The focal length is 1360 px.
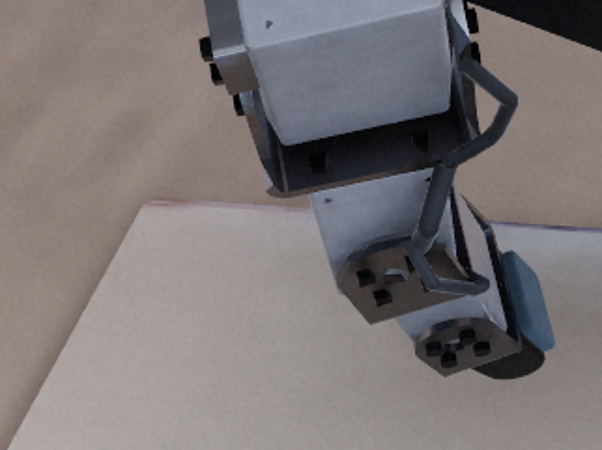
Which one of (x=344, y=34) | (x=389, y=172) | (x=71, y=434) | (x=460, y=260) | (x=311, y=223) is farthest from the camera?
(x=311, y=223)

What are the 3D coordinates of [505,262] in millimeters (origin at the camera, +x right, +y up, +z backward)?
(48, -9, -326)

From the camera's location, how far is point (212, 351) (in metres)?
0.447

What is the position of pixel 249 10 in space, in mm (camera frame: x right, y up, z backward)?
(-8, 32, -207)

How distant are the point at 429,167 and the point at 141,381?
0.228 metres

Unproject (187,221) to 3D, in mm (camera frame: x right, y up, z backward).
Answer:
(-41, 1, -494)

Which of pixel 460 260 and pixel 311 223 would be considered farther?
pixel 311 223

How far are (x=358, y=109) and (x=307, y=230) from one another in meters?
0.244

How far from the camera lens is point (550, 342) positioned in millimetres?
327

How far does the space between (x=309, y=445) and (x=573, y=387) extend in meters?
0.079

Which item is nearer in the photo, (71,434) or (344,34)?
(344,34)

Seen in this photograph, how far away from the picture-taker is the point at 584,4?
232 mm

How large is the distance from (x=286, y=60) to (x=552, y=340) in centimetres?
14.4

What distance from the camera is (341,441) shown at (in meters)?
0.407

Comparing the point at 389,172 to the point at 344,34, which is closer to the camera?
the point at 344,34

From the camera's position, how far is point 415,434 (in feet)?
1.319

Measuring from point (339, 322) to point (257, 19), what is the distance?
0.799 feet

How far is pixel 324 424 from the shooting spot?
414 millimetres

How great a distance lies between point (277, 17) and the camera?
20.6 centimetres

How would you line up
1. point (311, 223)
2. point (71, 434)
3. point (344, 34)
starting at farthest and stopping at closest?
point (311, 223) > point (71, 434) > point (344, 34)

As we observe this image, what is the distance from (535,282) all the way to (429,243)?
0.304 ft

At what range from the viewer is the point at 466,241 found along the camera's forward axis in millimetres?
285

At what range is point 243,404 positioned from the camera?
0.428 metres
